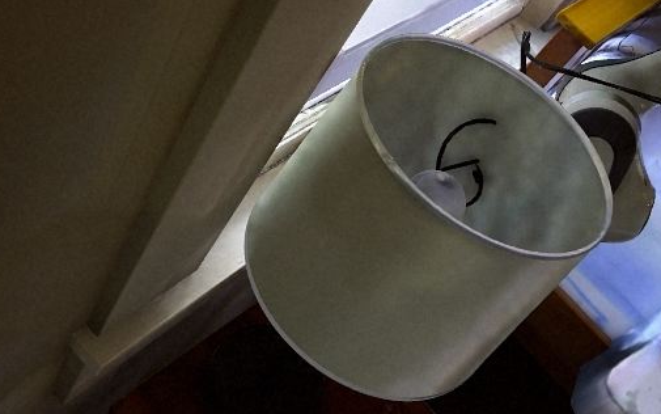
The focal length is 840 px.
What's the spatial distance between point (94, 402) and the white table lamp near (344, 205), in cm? 65.3
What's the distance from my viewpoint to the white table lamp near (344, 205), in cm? 68.7
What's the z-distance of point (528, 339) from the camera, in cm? 145.5
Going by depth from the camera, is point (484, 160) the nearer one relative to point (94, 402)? yep
